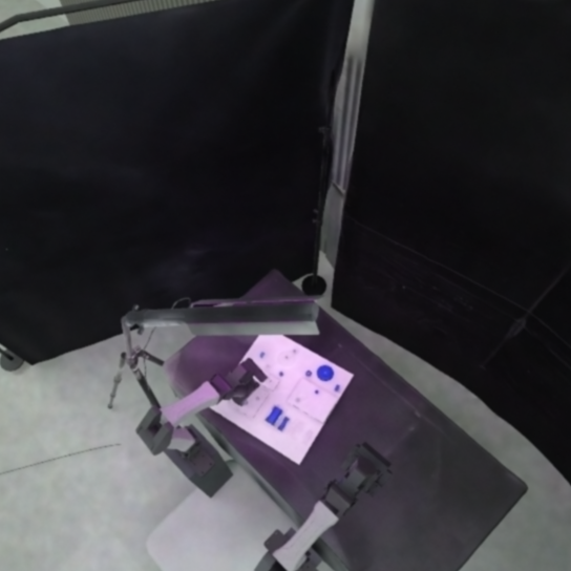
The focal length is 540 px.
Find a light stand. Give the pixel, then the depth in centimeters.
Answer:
(260, 322), 130.1 centimeters

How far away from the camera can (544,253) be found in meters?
1.77

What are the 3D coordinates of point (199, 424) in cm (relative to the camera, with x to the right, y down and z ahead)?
(-43.4, 70.4, 265.4)

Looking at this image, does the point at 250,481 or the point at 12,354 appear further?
the point at 12,354

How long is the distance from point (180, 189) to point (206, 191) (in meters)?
0.11

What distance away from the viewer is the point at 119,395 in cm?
273.7

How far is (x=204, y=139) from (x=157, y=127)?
17.5 centimetres

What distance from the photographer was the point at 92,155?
1845 mm

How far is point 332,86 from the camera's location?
1842 millimetres

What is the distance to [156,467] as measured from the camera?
8.376ft

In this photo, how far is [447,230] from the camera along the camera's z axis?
77.10 inches

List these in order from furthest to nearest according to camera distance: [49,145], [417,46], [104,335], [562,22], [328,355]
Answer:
[104,335] > [328,355] > [49,145] > [417,46] > [562,22]

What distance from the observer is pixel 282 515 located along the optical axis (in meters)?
2.23

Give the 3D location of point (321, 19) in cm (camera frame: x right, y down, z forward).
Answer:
(10.0, -76.2, 160.9)

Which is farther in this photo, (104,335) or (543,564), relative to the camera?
(104,335)

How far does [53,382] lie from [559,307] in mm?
2389

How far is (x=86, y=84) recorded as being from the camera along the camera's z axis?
1.59m

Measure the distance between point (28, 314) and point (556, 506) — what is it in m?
2.59
